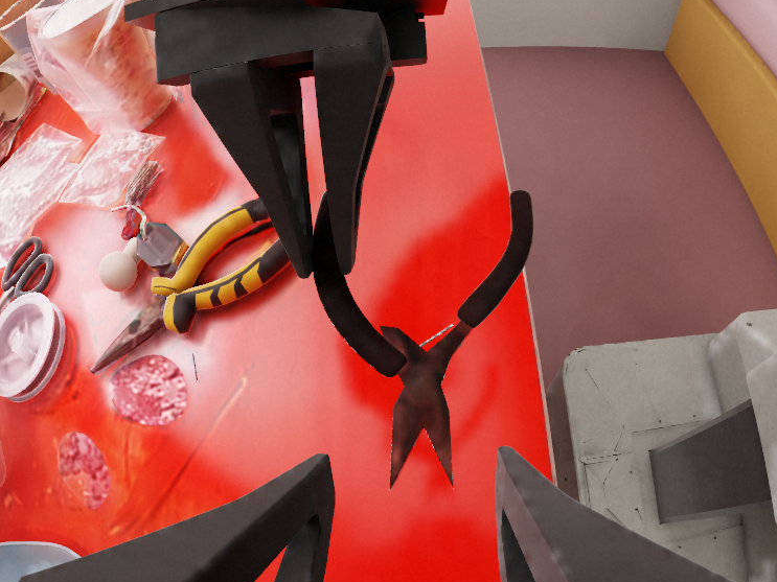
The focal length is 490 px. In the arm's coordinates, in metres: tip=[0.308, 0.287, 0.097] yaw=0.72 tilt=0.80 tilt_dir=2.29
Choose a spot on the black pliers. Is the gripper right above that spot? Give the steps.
Black pliers: pixel (417, 414)
Where the gripper would land: (434, 505)
Error right in the picture ≈ -0.002 m
Error up in the picture ≈ 0.023 m
Picture right, in the arm's axes = (cos(yaw), sin(yaw)) = (cos(0.72), sin(0.72)) = (0.752, 0.659)
Picture up, in the arm's axes = (-sin(yaw), cos(yaw)) = (-0.659, 0.752)
Move = error right × picture right + error up × picture up = -0.002 × (0.752, 0.659) + 0.023 × (-0.659, 0.752) = (-0.017, 0.016) m
Target = tip + move = (0.308, 0.287) + (-0.017, 0.016) = (0.291, 0.303) m
Length of the move = √((-0.017)² + 0.016²) = 0.023 m
Lined up (within 0.02 m)? 0.023 ≥ 0.02, so no
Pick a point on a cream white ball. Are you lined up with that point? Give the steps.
Cream white ball: pixel (116, 266)
Where the gripper would land: (434, 505)
Error right in the picture ≈ -0.208 m
Error up in the picture ≈ 0.125 m
Picture right, in the arm's axes = (cos(yaw), sin(yaw)) = (cos(0.72), sin(0.72)) = (0.752, 0.659)
Picture up, in the arm's axes = (-sin(yaw), cos(yaw)) = (-0.659, 0.752)
Move = error right × picture right + error up × picture up = -0.208 × (0.752, 0.659) + 0.125 × (-0.659, 0.752) = (-0.239, -0.043) m
Target = tip + move = (0.308, 0.287) + (-0.239, -0.043) = (0.069, 0.244) m
Length of the move = √((-0.239)² + (-0.043)²) = 0.243 m
Lined up (within 0.02 m)? 0.243 ≥ 0.02, so no
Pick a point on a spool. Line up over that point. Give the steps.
Spool: pixel (33, 357)
Where the gripper would land: (434, 505)
Error right in the picture ≈ -0.288 m
Error up in the picture ≈ 0.065 m
Picture right, in the arm's axes = (cos(yaw), sin(yaw)) = (cos(0.72), sin(0.72)) = (0.752, 0.659)
Picture up, in the arm's axes = (-sin(yaw), cos(yaw)) = (-0.659, 0.752)
Move = error right × picture right + error up × picture up = -0.288 × (0.752, 0.659) + 0.065 × (-0.659, 0.752) = (-0.259, -0.141) m
Target = tip + move = (0.308, 0.287) + (-0.259, -0.141) = (0.049, 0.146) m
Length of the move = √((-0.259)² + (-0.141)²) = 0.295 m
Lined up before the move (within 0.02 m)? 0.295 ≥ 0.02, so no
